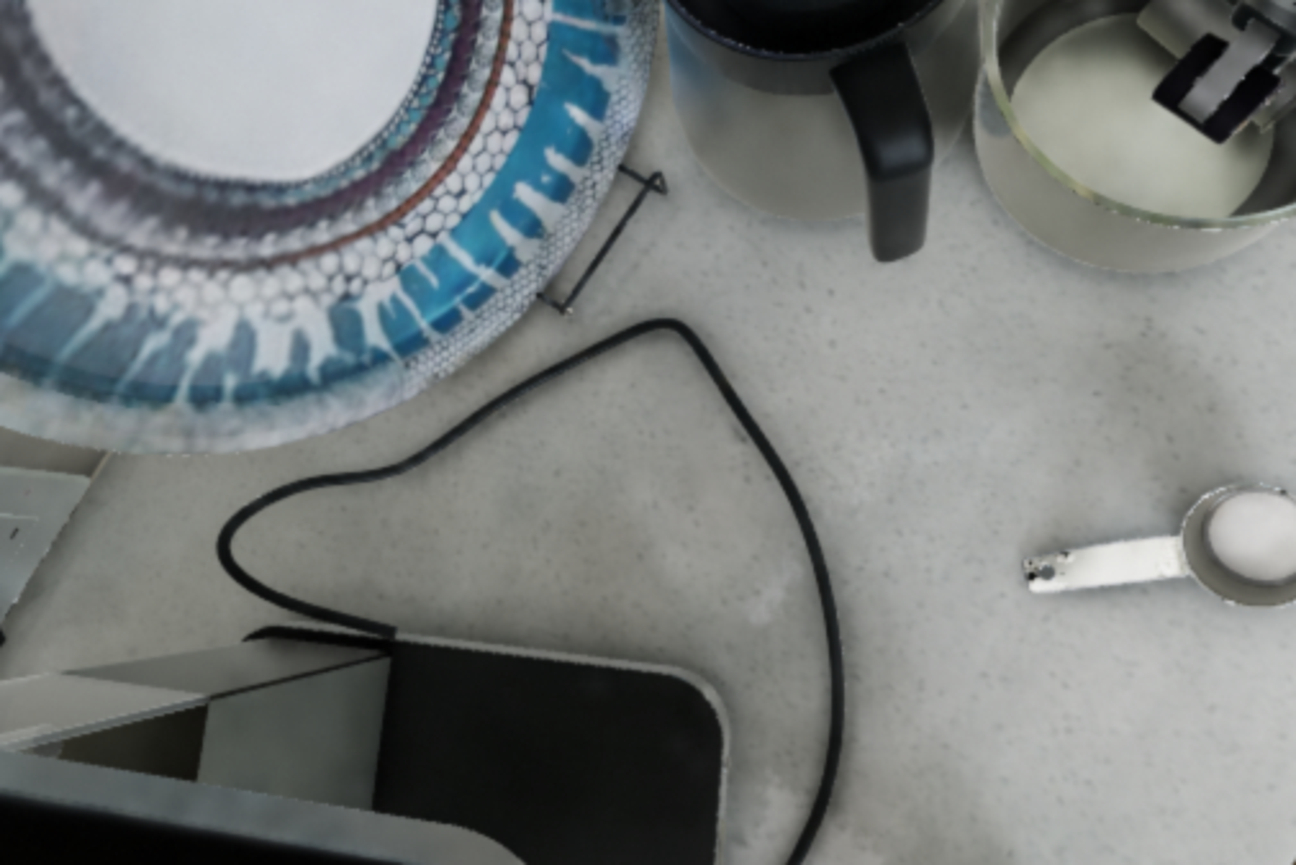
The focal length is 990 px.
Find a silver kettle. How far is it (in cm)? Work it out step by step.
Pixel: (850, 155)
Endpoints: (670, 65), (979, 65)
Span in the image = 979 − 670 = 309 px
Actual span ≈ 14.3 cm
Distance from the camera = focal length × actual span ÷ span in the image = 990 × 14.3 ÷ 309 = 45.8 cm
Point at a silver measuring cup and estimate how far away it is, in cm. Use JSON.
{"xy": [1279, 532], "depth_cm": 44.7}
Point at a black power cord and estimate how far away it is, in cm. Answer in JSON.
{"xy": [381, 630], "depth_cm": 50.0}
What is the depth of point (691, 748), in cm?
46.7
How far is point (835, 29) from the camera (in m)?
0.393
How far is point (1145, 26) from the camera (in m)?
0.494
